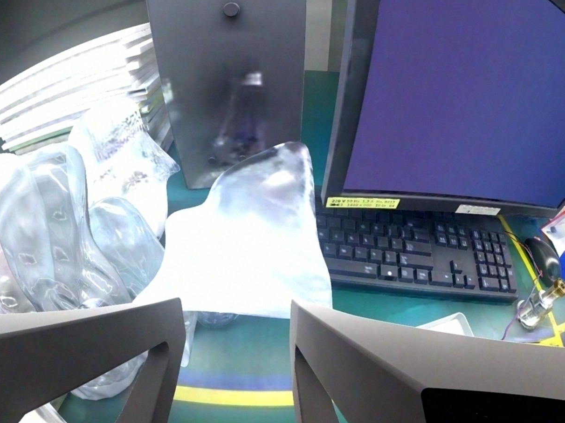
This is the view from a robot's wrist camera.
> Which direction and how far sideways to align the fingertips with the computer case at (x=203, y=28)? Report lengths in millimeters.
My estimate is 65mm to the left.
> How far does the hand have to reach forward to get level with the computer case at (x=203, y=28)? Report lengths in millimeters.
Roughly 230mm ahead of the tips.
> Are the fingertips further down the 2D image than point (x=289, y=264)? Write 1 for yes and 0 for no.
1.
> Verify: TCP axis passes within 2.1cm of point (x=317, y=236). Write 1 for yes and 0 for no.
0
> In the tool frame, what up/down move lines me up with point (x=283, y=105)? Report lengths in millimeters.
It's 130mm up.
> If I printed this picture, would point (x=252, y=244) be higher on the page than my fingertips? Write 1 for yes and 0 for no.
1.
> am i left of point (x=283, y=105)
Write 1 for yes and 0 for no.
1
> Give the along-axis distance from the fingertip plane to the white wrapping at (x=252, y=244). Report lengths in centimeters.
Around 11.6cm forward.
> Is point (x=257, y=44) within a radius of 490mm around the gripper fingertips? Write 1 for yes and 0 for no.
1
